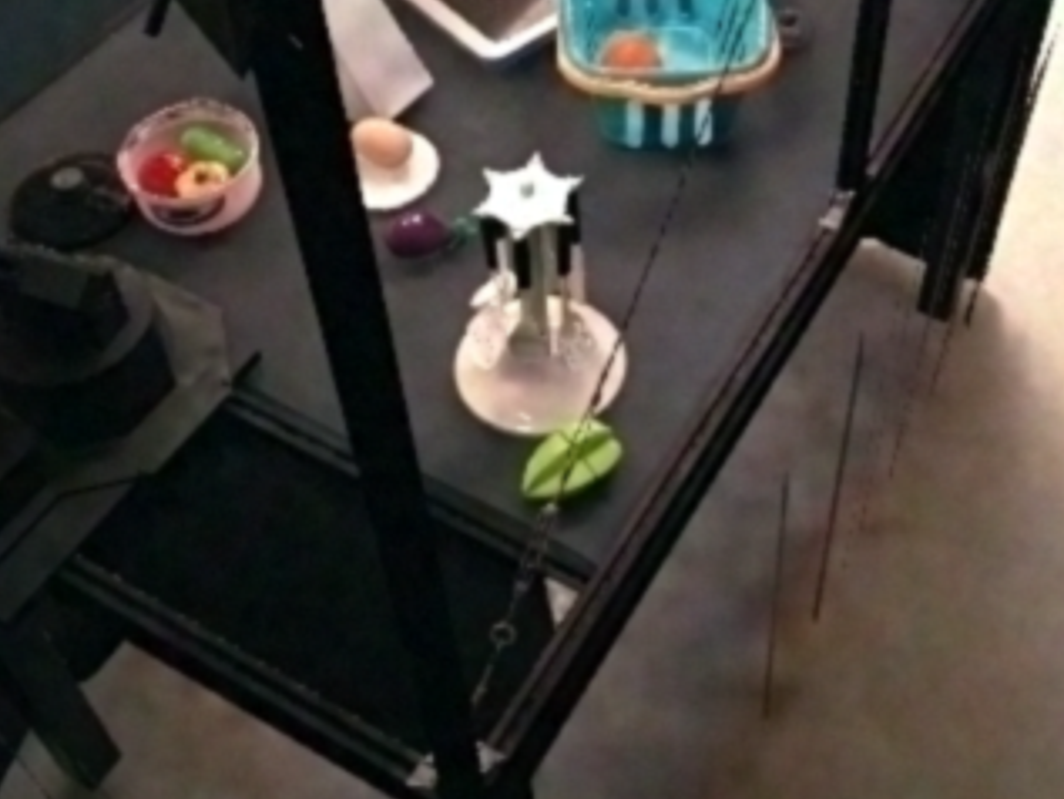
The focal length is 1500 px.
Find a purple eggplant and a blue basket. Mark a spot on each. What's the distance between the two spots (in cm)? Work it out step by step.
Purple eggplant: at (407, 229), depth ≈ 126.2 cm
Blue basket: at (696, 72), depth ≈ 127.0 cm
Difference in the image plane ≈ 27.7 cm
Depth difference = 127.0 - 126.2 = 0.8 cm
Distance = √(difference in the image plane² + depth difference²) = √(27.7² + 0.8²) = 27.7 cm
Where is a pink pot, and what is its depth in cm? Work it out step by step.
Pixel: (176, 213)
Edge pixels: (131, 189), (257, 146)
Span in pixels = √((257 - 131)² + (189 - 146)²) = 133 px
True span ≈ 11.4 cm
Depth = focal length × true span / span in pixels = 1500 × 11.4 / 133 = 128.6 cm
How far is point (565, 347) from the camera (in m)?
1.20
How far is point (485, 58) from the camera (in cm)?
142.4
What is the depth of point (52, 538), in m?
1.08
